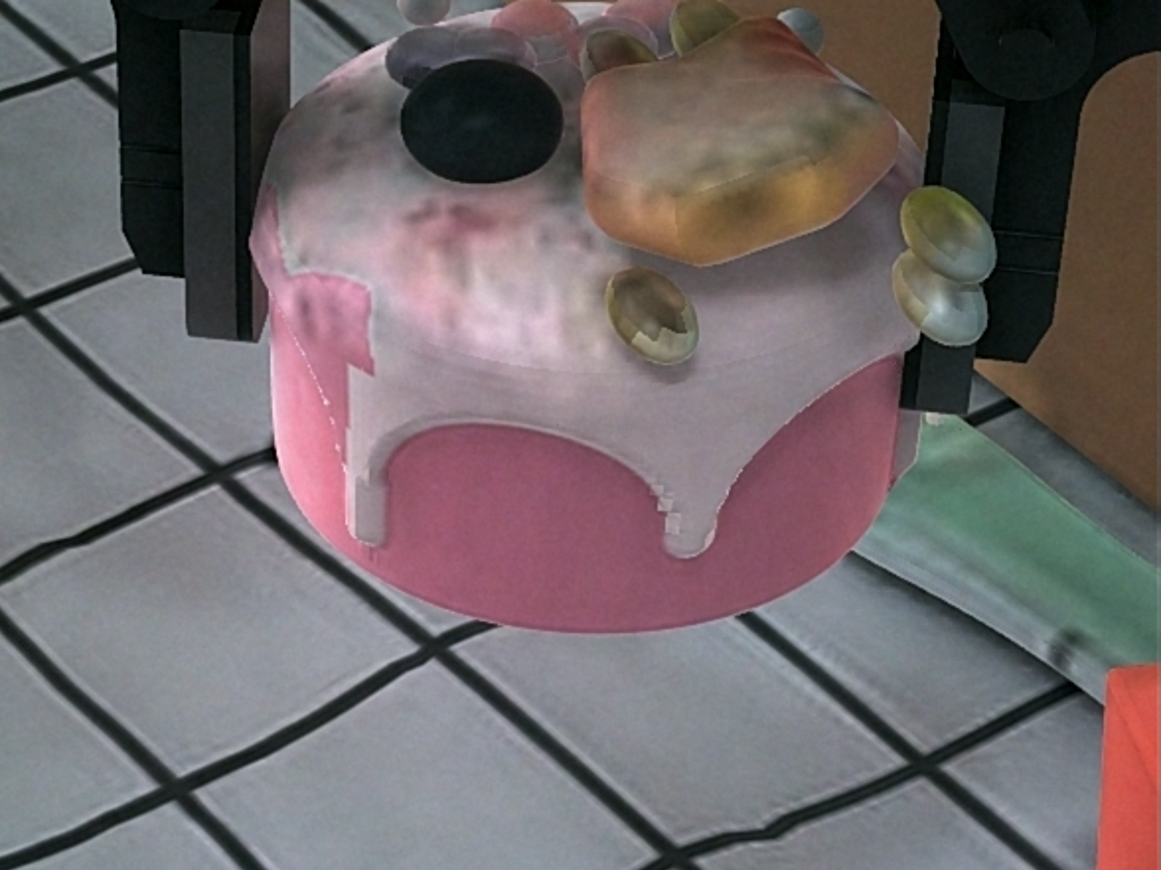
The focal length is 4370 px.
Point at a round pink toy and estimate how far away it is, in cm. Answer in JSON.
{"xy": [731, 308], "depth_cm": 39.9}
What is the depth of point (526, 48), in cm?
41.6
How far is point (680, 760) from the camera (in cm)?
52.3
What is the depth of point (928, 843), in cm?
51.6
